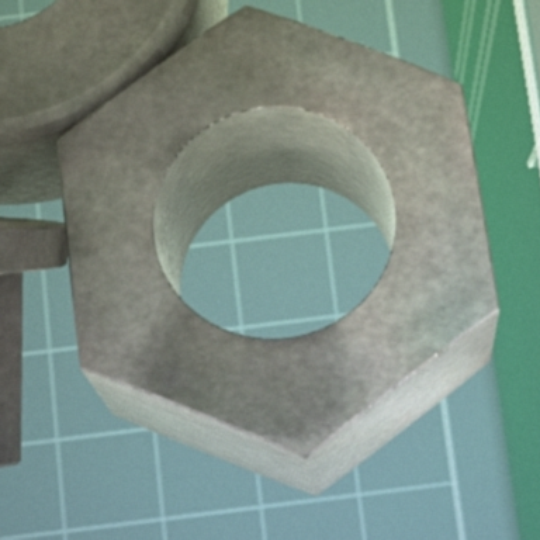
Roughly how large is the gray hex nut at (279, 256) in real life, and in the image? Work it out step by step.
True size ≈ 10.4 cm
Opposite edges: (250, 7), (307, 491)
Size in pixels = √((307 − 250)² + (491 − 7)²) = 487 px
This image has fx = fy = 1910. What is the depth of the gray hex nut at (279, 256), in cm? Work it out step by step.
Depth = focal length × true size ÷ size in pixels = 1910 × 10.4 ÷ 487 = 40.8 cm
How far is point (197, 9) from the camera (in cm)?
41.4
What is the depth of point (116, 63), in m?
0.405
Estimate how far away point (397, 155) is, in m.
0.398
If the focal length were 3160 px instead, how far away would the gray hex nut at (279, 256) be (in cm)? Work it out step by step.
Depth = focal length × true size ÷ size in pixels = 3160 × 10.4 ÷ 487 = 67.5 cm
